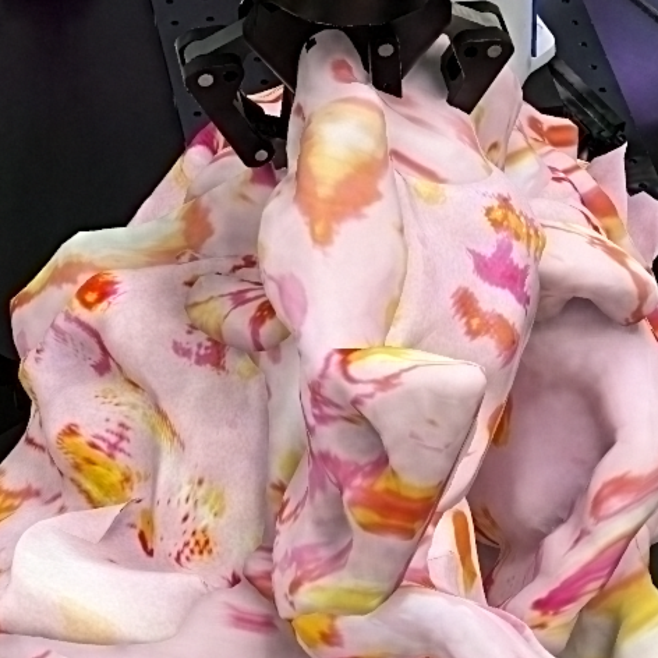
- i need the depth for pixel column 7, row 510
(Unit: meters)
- Depth: 1.166m.
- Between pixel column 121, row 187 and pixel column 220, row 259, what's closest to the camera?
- Closer: pixel column 220, row 259
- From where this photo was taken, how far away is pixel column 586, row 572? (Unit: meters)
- 1.132m.
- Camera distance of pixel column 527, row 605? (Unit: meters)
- Looks like 1.143m.
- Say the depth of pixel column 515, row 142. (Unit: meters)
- Depth: 1.175m.
